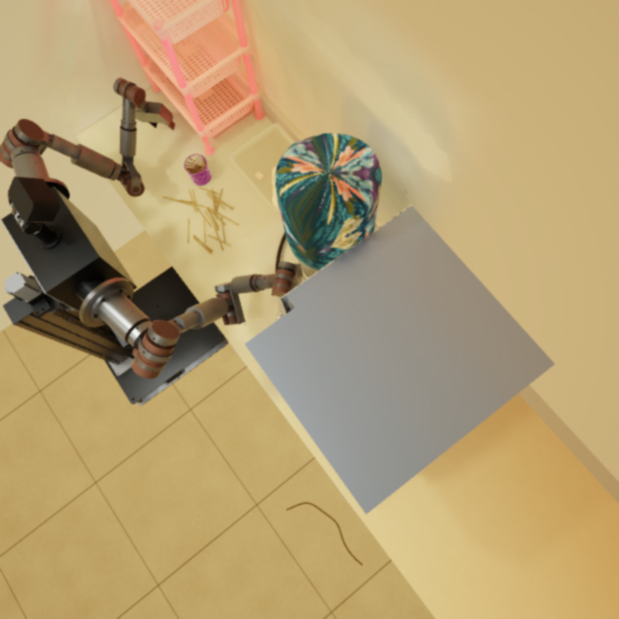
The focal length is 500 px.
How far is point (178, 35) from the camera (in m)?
1.542
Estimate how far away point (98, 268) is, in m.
1.457
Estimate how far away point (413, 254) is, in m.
1.358
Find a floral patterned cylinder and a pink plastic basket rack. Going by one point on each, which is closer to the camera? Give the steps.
Floral patterned cylinder: pixel (334, 214), depth ~ 124.8 cm
Pink plastic basket rack: pixel (196, 20), depth ~ 154.2 cm
Depths: 124.8 < 154.2
Answer: floral patterned cylinder
